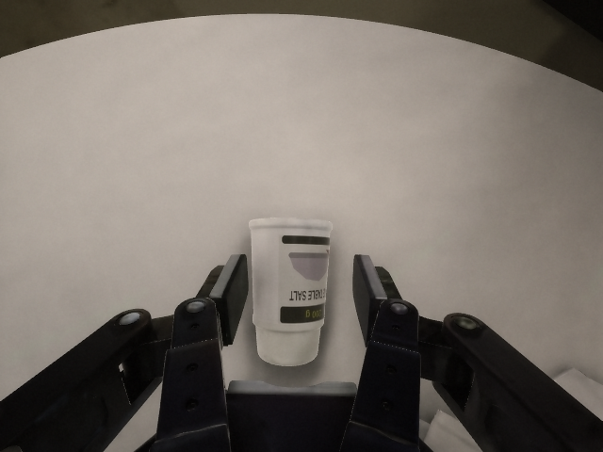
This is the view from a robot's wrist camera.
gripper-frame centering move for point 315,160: right by 1 centimetre and up by 4 centimetres
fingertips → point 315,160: 8 centimetres
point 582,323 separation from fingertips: 17 centimetres
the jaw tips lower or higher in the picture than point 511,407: higher
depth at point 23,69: 20 centimetres
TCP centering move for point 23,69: left by 18 centimetres and up by 10 centimetres
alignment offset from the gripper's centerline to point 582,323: right by 17 centimetres and down by 4 centimetres
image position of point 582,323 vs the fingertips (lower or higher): lower
